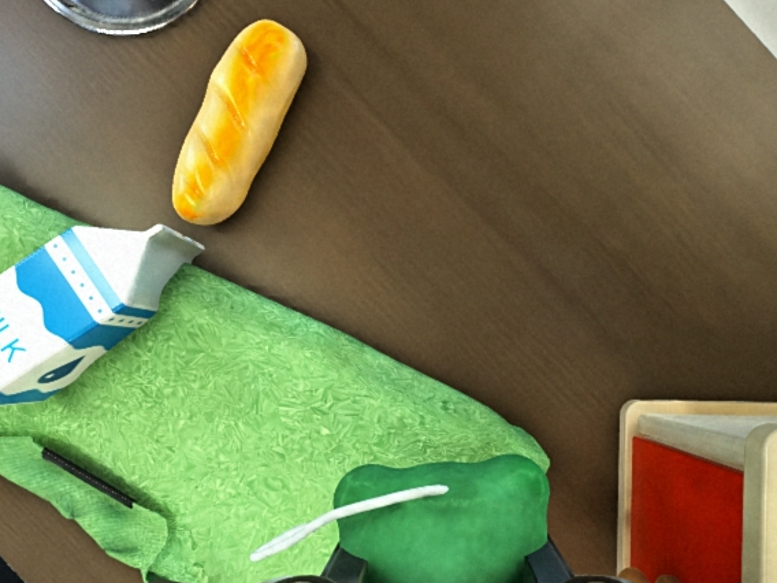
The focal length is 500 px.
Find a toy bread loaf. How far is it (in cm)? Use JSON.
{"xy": [230, 147], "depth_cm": 22.1}
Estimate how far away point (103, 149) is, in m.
0.242
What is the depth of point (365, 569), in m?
0.084
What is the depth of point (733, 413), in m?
0.235
